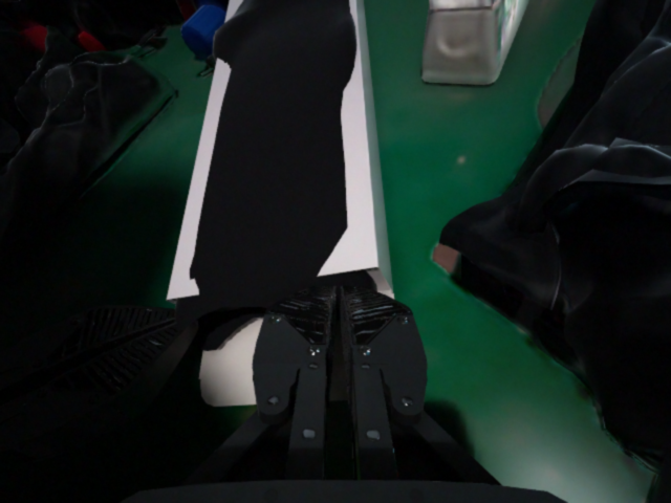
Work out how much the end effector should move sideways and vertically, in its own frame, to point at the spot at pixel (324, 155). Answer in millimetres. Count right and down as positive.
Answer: -8, -65
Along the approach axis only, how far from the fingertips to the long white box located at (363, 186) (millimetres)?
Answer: 21
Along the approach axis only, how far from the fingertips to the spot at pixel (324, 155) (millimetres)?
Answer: 44
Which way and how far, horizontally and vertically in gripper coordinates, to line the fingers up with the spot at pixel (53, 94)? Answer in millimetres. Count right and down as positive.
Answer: -283, -109
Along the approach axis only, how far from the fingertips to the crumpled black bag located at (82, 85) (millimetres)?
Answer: 204
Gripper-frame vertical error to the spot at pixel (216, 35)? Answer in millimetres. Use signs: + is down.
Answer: -156
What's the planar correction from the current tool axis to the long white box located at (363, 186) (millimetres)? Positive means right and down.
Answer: 14, -51
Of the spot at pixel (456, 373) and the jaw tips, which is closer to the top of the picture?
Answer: the jaw tips
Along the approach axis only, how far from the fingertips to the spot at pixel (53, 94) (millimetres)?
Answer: 214
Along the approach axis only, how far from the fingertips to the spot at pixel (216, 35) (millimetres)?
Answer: 189
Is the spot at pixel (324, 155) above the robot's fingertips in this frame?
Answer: yes
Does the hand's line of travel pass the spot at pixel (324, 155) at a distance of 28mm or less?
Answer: no
